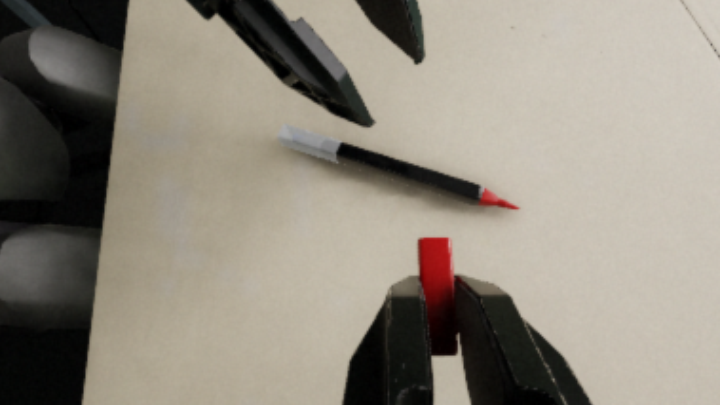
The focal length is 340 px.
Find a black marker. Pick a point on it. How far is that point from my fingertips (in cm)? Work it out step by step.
Where the fingertips would meet: at (436, 282), depth ≈ 10.9 cm
Black marker: at (371, 160), depth ≈ 19.8 cm
Forward = object depth − fingertip depth = 19.8 − 10.9 = 8.9 cm
Right of the fingertips ≈ -2.4 cm
Down from the fingertips ≈ -5.5 cm
Straight-line distance = √(forward² + right² + down²) = √(8.9² + (-2.4)² + (-5.5)²) = 10.7 cm
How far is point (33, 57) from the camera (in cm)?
34.5
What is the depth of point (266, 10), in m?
0.126
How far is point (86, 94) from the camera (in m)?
0.374
